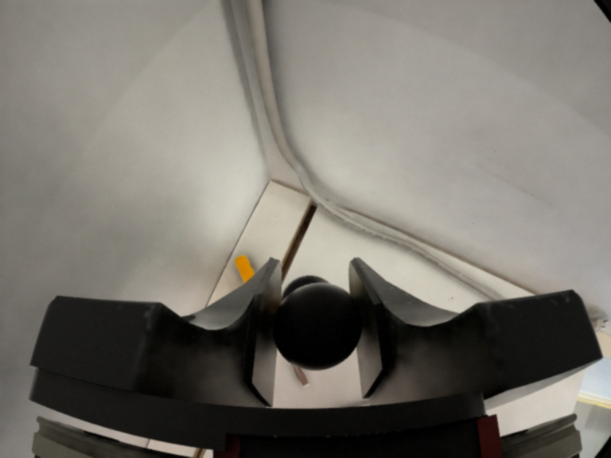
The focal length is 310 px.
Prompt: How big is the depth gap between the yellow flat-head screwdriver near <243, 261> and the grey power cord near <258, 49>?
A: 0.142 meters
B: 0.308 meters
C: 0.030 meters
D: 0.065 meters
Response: A: 0.142 meters

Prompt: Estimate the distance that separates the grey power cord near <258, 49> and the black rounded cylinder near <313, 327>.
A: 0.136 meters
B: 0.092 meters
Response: A: 0.136 meters

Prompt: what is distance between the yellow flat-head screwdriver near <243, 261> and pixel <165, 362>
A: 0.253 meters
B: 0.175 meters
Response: A: 0.253 meters

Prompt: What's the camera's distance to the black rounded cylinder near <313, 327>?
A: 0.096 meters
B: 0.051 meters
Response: A: 0.096 meters

